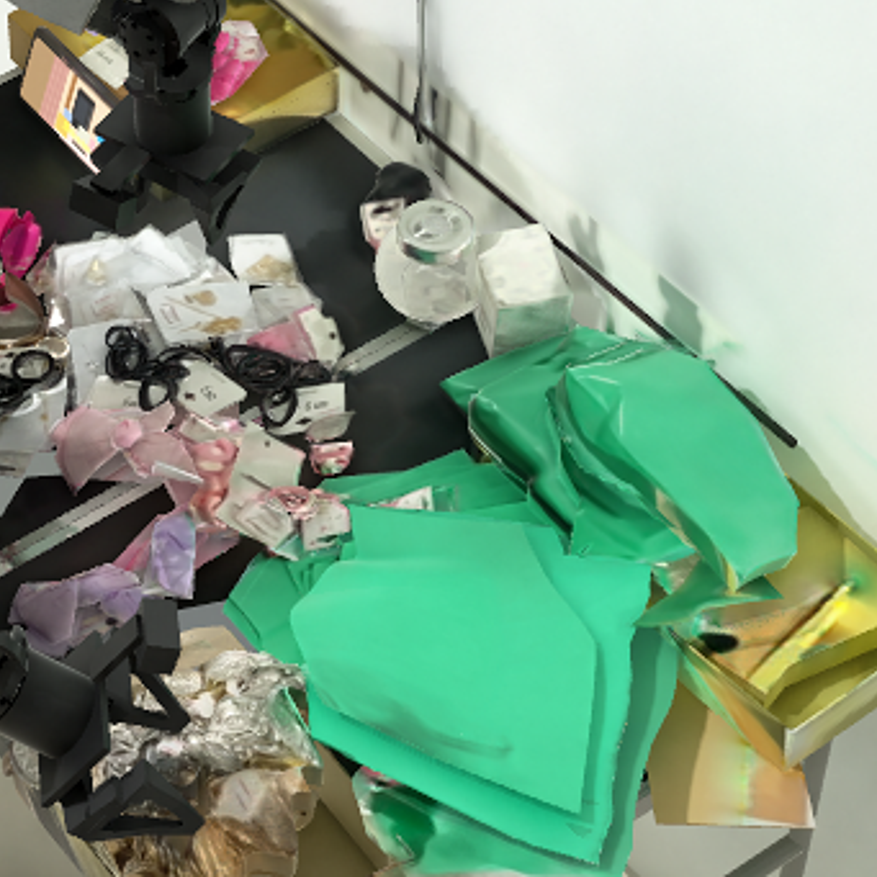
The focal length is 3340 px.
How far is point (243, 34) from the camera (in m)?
2.836
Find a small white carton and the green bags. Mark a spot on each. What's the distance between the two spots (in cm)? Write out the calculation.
Small white carton: pixel (515, 299), depth ~ 260.7 cm
Green bags: pixel (497, 675), depth ~ 235.2 cm
Offset across the image ~ 27.3 cm
Depth offset = 260.7 - 235.2 = 25.5 cm
Total distance = sqrt(offset across the image**2 + depth offset**2) = sqrt(27.3**2 + 25.5**2) = 37.4 cm
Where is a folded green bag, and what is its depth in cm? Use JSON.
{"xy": [731, 466], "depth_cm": 244.1}
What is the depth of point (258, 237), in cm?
274.2
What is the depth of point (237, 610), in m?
2.476
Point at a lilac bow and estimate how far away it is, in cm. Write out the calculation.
Location: (181, 541)
Edges: (166, 596), (174, 514)
Span in pixels = sqrt((174 - 166)**2 + (596 - 514)**2) = 82 px
True span ~ 6.4 cm
Distance from the camera = focal length * true span / span in pixels = 3340 * 6.4 / 82 = 260.7 cm
